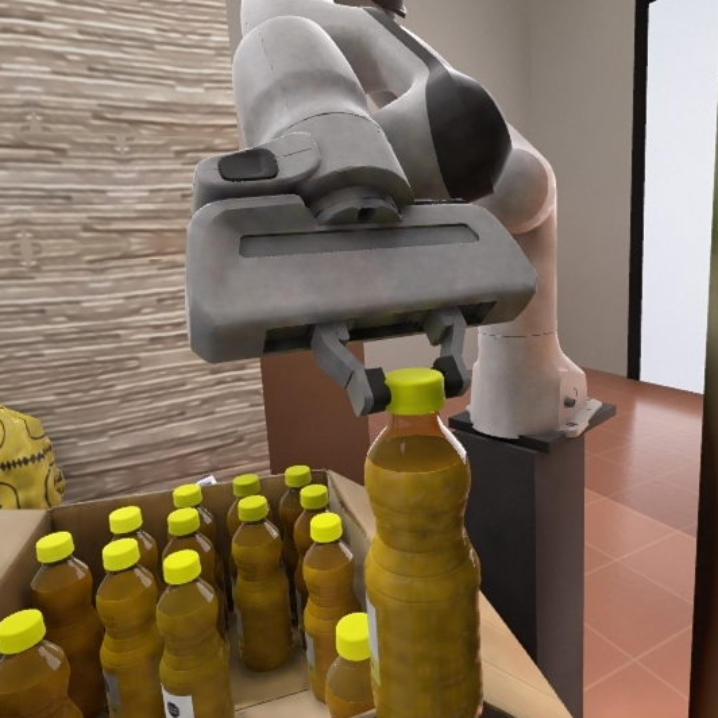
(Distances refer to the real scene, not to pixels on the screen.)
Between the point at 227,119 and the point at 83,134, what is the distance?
316 millimetres

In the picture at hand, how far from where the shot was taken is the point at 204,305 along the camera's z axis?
256mm

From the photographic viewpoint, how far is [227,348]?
0.271 metres

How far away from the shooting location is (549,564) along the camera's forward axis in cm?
78.9

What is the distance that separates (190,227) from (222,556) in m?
0.577

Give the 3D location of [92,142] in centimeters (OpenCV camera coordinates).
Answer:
(-58.0, -47.4, 121.6)

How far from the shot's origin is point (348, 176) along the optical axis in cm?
29.8

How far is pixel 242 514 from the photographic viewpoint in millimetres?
623

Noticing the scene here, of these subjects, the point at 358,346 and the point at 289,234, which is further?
the point at 358,346

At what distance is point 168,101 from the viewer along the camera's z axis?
4.140 ft

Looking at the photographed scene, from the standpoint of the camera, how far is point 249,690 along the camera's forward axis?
62.6 centimetres

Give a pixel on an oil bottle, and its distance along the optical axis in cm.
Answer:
(180, 671), 52.4 cm

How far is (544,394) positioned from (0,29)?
1.260 meters

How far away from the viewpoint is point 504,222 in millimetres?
657

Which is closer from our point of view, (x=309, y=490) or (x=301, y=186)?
(x=301, y=186)

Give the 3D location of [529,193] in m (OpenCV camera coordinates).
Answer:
(0.200, -0.194, 0.631)

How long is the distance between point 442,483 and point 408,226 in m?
0.148

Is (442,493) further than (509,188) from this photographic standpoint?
No
